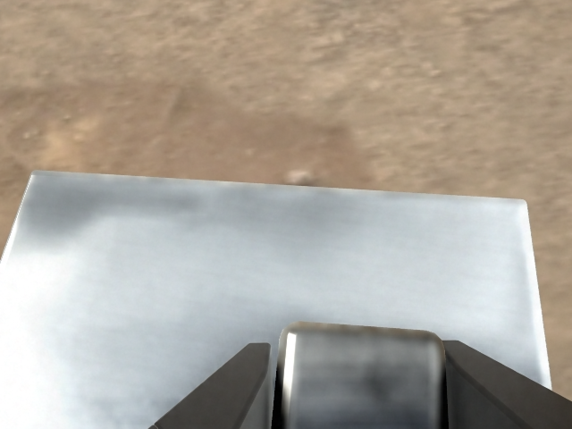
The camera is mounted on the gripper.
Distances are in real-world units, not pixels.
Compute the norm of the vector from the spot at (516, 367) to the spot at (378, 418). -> About 5.7 cm.
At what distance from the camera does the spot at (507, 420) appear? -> Roughly 7.4 cm.
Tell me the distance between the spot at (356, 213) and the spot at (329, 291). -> My estimate is 2.3 cm.
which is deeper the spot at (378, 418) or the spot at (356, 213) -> That's the spot at (356, 213).
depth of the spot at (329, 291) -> I'd estimate 14.1 cm.
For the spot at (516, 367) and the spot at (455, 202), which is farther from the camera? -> The more distant is the spot at (455, 202).
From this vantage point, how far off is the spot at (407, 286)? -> 14.2 cm, roughly.
